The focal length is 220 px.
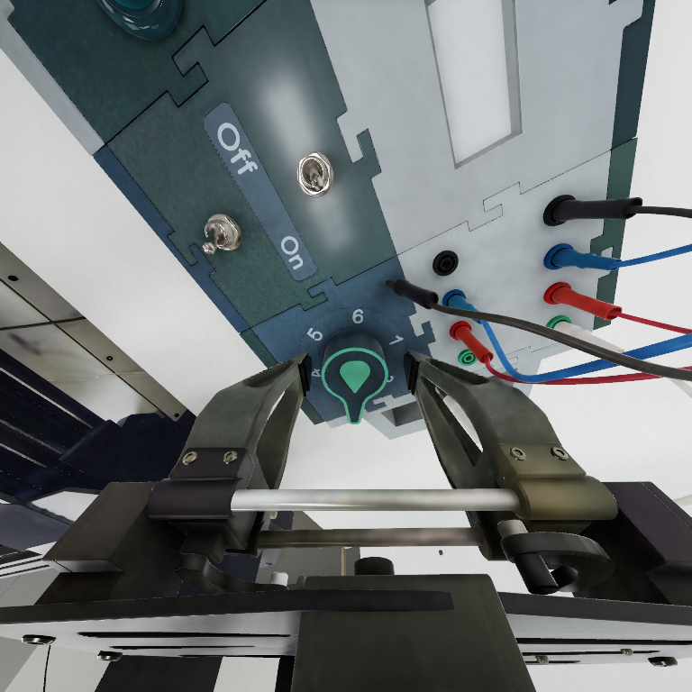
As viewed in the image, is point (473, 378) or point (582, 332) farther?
point (582, 332)

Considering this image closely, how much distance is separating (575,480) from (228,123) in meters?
0.17

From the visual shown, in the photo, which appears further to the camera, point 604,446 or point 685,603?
point 604,446

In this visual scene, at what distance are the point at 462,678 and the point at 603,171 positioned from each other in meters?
0.18

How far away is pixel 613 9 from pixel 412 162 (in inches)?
3.05

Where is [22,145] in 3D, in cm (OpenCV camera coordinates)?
(-23.2, -14.4, 15.7)

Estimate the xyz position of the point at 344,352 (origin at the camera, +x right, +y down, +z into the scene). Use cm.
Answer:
(-0.1, 0.4, 12.7)

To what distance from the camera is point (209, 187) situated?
0.341 feet

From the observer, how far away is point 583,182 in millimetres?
103

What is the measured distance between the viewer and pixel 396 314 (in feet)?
0.45

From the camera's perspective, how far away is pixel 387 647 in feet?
0.09

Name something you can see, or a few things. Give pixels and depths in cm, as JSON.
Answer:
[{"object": "blue plug", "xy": [594, 260], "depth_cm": 10.0}, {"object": "red plug", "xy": [468, 334], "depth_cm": 13.0}, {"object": "black plug", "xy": [409, 292], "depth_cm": 9.8}]

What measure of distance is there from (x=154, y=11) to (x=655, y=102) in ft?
0.94

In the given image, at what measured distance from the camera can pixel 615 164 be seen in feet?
0.33

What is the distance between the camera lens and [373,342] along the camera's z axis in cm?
13.7

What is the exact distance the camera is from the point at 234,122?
9.2cm

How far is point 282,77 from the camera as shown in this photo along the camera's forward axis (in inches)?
3.39

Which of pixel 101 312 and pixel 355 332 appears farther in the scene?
pixel 101 312
